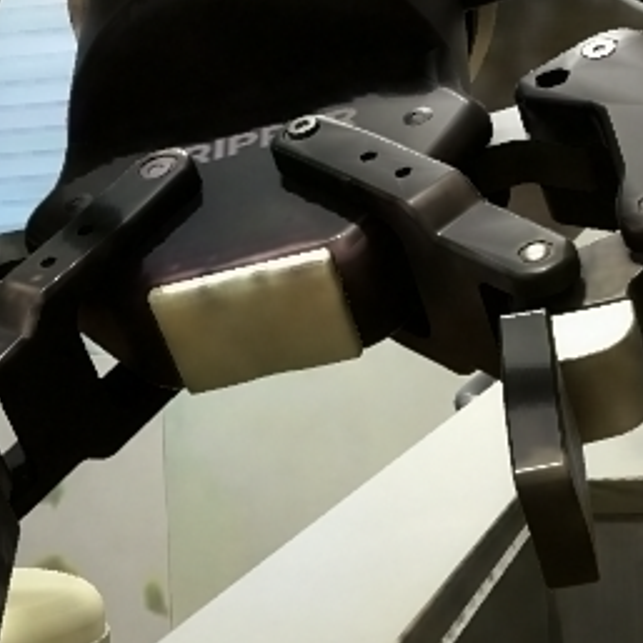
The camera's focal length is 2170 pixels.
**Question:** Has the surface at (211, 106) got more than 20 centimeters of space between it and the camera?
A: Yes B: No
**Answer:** A

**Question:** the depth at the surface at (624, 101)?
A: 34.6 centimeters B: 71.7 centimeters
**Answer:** A

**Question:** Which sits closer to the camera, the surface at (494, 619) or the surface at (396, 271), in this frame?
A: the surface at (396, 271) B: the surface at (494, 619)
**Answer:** A

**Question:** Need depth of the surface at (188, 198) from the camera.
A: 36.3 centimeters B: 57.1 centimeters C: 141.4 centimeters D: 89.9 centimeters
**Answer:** A

